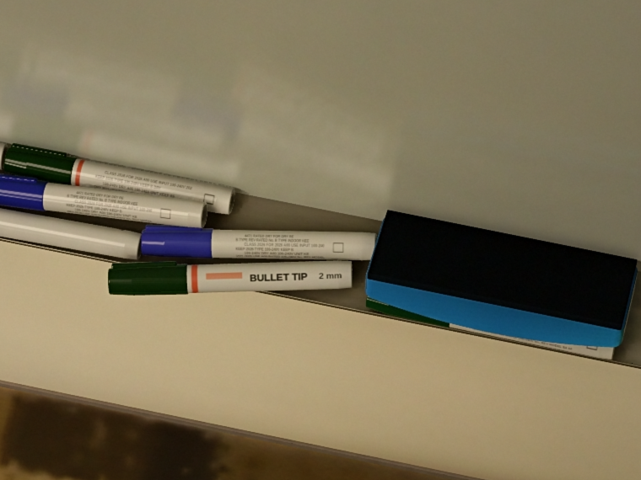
pixel x=56, y=424 z-depth (feet):
9
pixel x=56, y=424–the marker at x=286, y=276 distance (feet):
3
the marker at x=286, y=276 range from camera (feet):
6
measured depth of pixel x=491, y=192 (feet):
6
